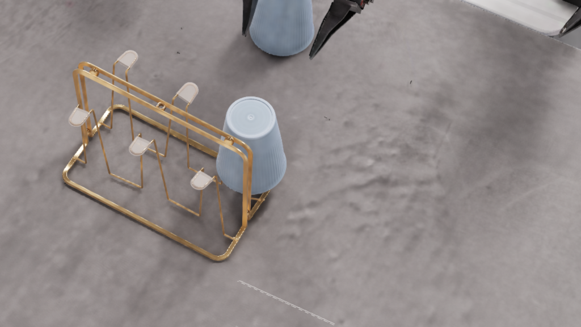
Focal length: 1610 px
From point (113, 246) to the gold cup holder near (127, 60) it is 0.7 ft.
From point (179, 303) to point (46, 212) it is 0.7 ft.
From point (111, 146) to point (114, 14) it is 0.7 ft.
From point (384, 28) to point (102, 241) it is 1.6 ft.
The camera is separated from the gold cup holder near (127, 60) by 6.2 ft.
